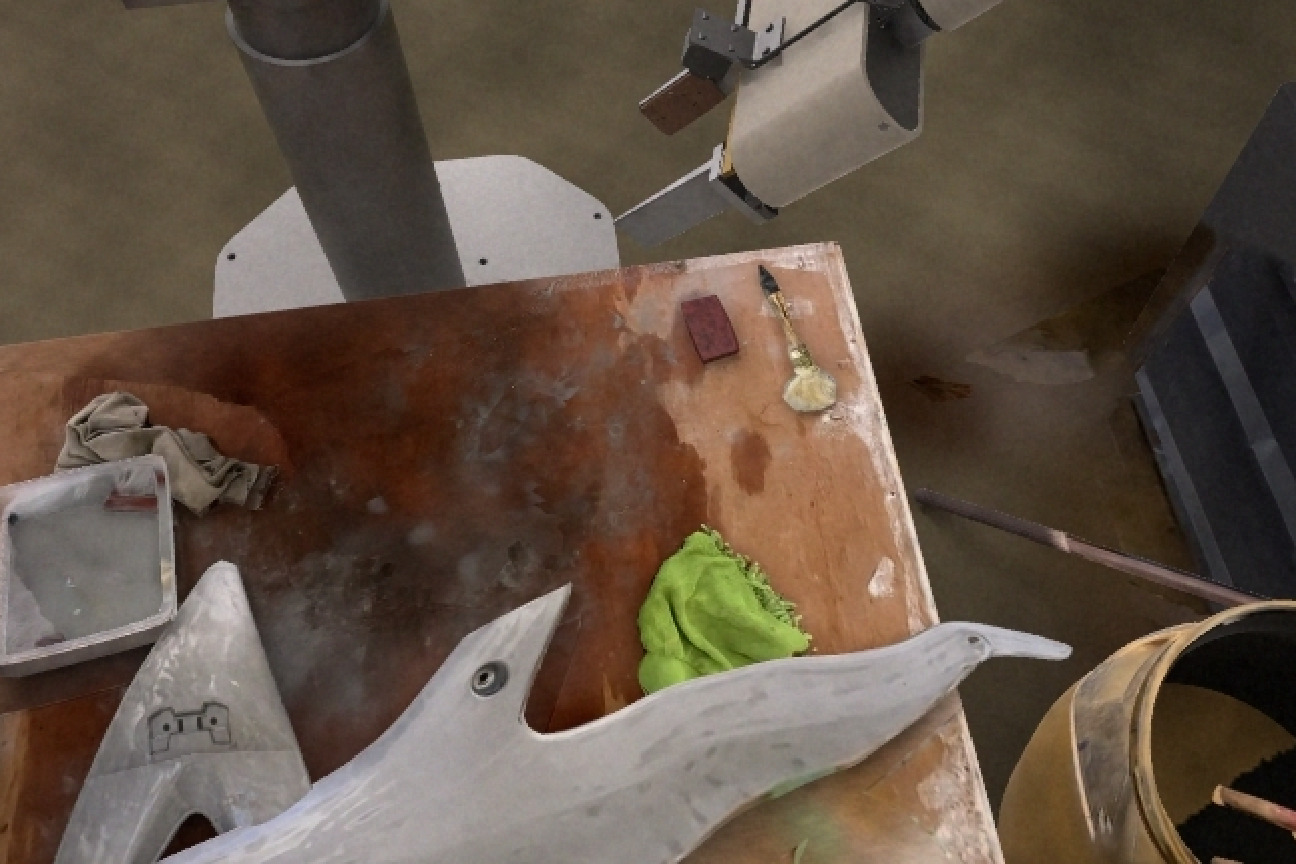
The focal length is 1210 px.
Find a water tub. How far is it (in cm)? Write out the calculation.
Pixel: (33, 531)
Edge pixels: (48, 476), (85, 660)
Span in pixels = √((85 − 48)² + (660 − 476)²) = 188 px
Real span ≈ 17.6 cm
Distance = focal length × real span / span in pixels = 1210 × 17.6 / 188 = 113.3 cm
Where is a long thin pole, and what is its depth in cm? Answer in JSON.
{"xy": [1037, 533], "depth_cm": 174.6}
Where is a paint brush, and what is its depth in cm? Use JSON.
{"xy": [814, 378], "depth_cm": 120.4}
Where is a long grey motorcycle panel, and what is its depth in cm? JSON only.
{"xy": [467, 778], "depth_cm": 97.0}
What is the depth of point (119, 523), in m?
1.123
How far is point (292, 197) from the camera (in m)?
1.798
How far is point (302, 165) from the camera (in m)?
1.281
